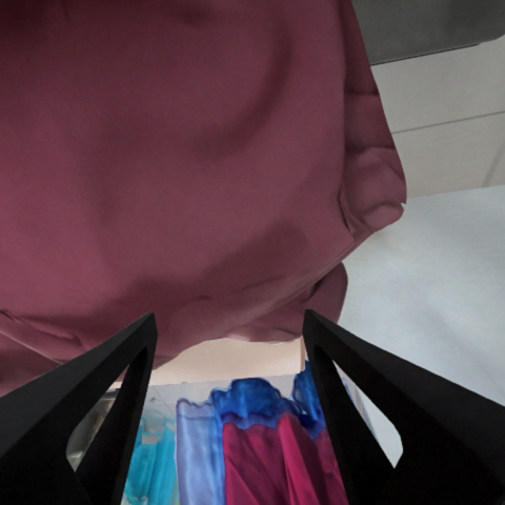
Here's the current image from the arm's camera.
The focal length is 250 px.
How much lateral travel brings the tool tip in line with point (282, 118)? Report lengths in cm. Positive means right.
2.5
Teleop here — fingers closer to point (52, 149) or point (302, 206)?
point (302, 206)
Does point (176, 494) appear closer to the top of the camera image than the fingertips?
no
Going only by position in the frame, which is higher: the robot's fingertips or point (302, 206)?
point (302, 206)
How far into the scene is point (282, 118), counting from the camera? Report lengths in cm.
11.7
